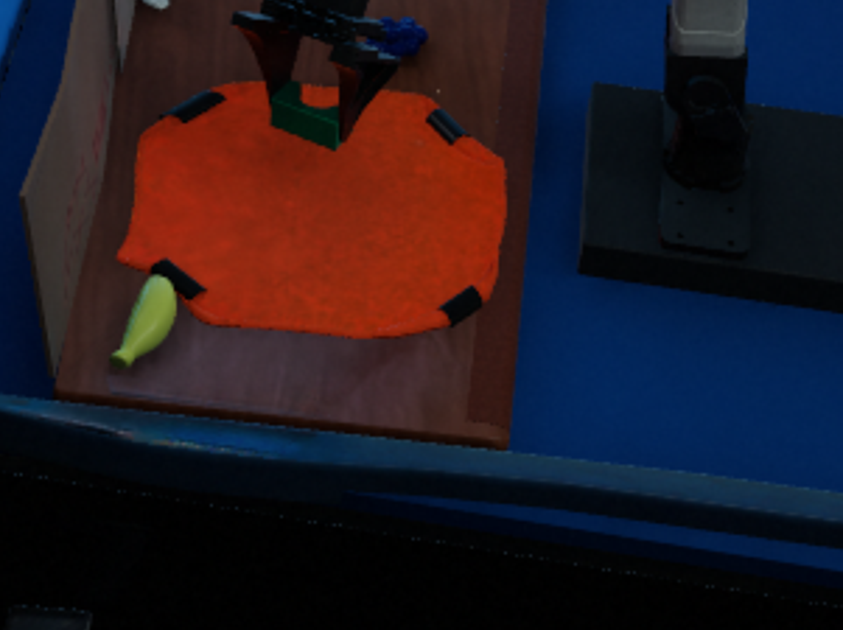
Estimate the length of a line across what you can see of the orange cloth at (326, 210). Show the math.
Physical size ~ 30.0 cm
Opposite edges: (134, 193), (503, 226)
Apparent size = sqrt((503 - 134)**2 + (226 - 193)**2) = 370 px
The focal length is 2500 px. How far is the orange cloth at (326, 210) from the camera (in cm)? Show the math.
Depth = focal length * physical size / apparent size = 2500 * 30.0 / 370 = 202.7 cm
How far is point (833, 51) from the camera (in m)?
2.261
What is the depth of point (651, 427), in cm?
190.2
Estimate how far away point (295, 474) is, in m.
1.836
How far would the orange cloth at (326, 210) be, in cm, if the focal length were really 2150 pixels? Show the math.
Depth = focal length * physical size / apparent size = 2150 * 30.0 / 370 = 174.3 cm
